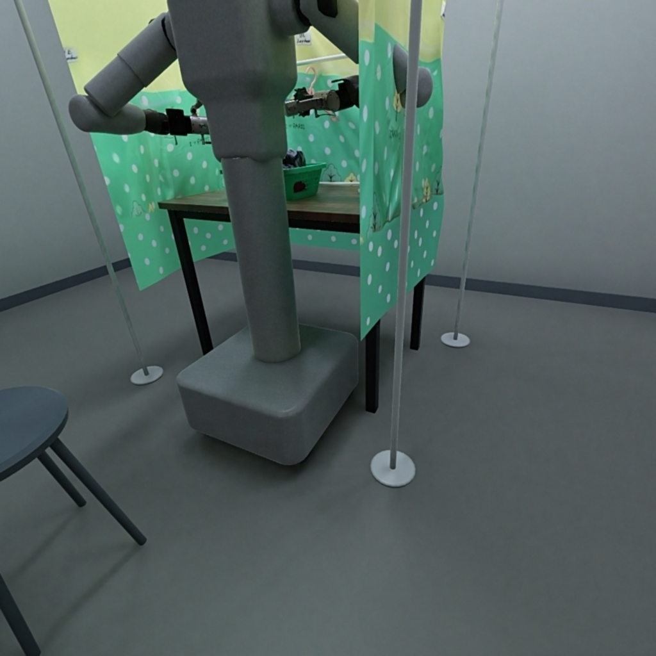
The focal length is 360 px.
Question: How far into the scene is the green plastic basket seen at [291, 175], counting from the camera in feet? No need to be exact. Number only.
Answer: 4

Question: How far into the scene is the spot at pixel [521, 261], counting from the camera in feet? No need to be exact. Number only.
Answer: 7

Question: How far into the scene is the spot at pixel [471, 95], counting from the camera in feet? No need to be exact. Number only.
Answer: 6

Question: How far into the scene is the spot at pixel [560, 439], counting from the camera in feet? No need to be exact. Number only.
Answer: 4

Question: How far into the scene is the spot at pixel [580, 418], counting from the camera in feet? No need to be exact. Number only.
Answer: 4

